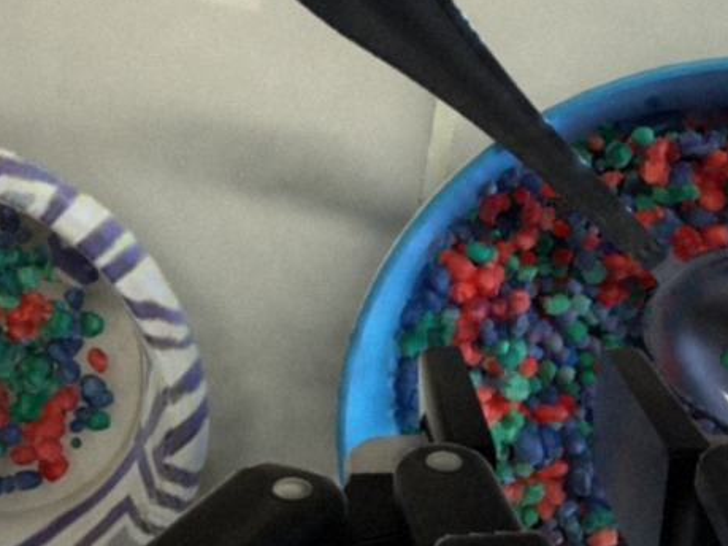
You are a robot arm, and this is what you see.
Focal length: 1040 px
Which sits in front relative to the camera, the spot at <714, 288> or the spot at <305, 388>? Tell me briefly.
The spot at <714, 288>, I think.

Which sits in front relative to the camera, the spot at <56, 365> or the spot at <508, 367>? Tell me briefly.
The spot at <508, 367>, I think.

Which sits in front relative to the camera, the spot at <574, 505> or the spot at <614, 430>? Tell me briefly.
The spot at <614, 430>, I think.

What depth does the camera see the spot at <84, 84> at? Answer in a sentence.
It's about 0.284 m away.

So how far is the spot at <614, 430> from the spot at <714, 288>? Tell me briefly.
roughly 0.122 m

